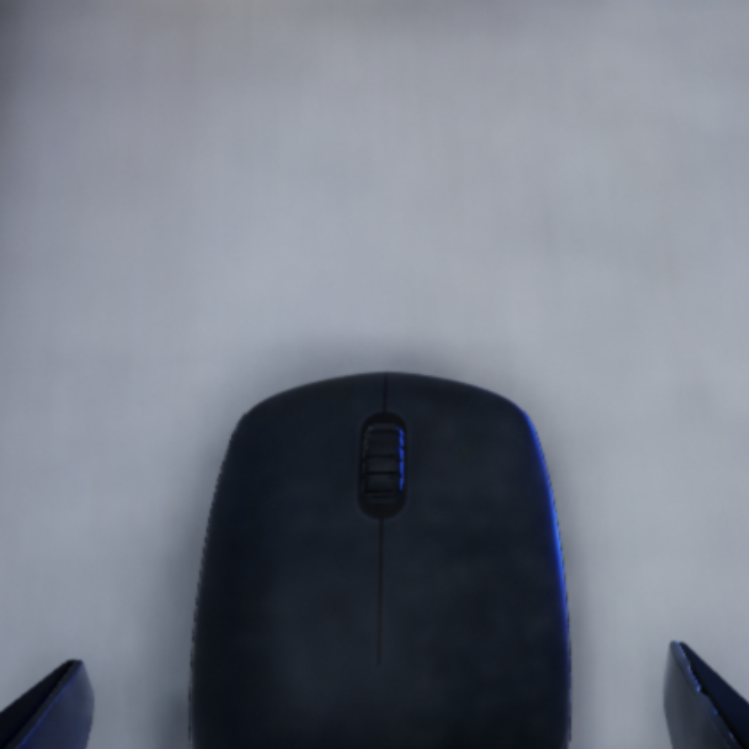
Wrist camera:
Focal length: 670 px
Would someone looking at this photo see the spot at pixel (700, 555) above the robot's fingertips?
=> Yes.
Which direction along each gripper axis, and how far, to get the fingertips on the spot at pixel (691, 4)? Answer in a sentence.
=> In the end effector's own frame, reaching the spot at pixel (691, 4) takes a move of 7.7 centimetres to the right, 10.0 centimetres up and 12.9 centimetres forward.
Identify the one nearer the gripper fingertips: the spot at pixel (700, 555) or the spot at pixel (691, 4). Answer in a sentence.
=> Closest is the spot at pixel (700, 555).
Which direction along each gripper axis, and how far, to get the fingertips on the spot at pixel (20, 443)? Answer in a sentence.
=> Move the gripper 7.5 centimetres to the left, 1.8 centimetres up and 4.7 centimetres forward.
